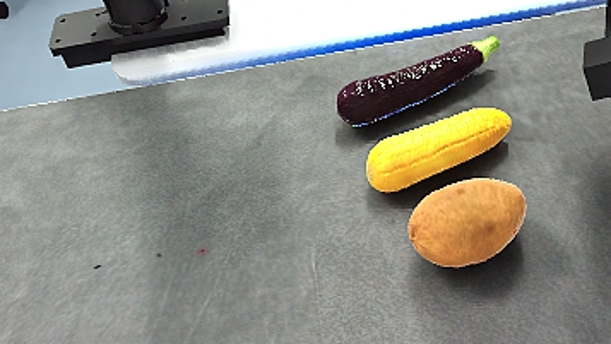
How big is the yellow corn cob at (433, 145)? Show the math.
Physical size ≈ 13.1 cm
Endpoints: (368, 174), (508, 114)
Size in pixels = √((508 - 368)² + (174 - 114)²) = 152 px
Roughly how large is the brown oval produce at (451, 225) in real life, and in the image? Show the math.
Physical size ≈ 8.6 cm
Endpoints: (409, 235), (525, 209)
Size in pixels = √((525 - 409)² + (235 - 209)²) = 119 px
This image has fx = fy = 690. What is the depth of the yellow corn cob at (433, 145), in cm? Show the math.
Distance = focal length × physical size / size in pixels = 690 × 13.1 / 152 = 59.5 cm
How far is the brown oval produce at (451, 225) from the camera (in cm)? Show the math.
Distance = focal length × physical size / size in pixels = 690 × 8.6 / 119 = 49.9 cm
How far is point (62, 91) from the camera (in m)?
2.06
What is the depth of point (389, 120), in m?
0.64
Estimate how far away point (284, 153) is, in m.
0.63
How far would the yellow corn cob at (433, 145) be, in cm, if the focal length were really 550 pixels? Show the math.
Distance = focal length × physical size / size in pixels = 550 × 13.1 / 152 = 47.4 cm
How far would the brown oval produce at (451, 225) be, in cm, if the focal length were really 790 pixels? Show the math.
Distance = focal length × physical size / size in pixels = 790 × 8.6 / 119 = 57.1 cm
